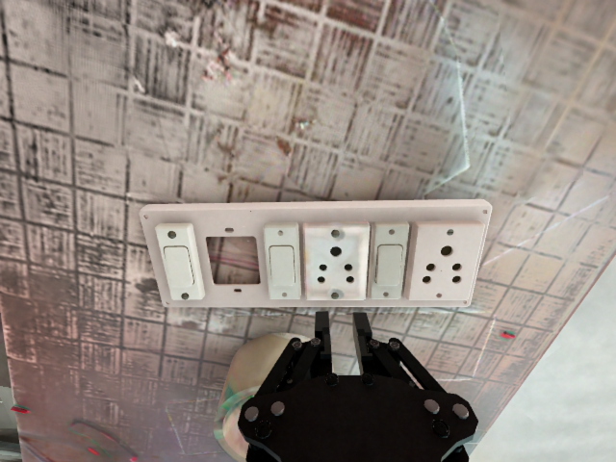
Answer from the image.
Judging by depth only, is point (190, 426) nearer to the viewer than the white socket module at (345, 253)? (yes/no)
No.
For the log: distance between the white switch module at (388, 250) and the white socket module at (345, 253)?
Roughly 0.028 metres in a straight line.
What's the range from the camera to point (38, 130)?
0.173 metres from the camera.
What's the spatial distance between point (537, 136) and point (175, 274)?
My estimate is 0.261 metres.
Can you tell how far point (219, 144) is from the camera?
Its depth is about 0.180 metres.
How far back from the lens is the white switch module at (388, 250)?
I'd estimate 0.181 metres.
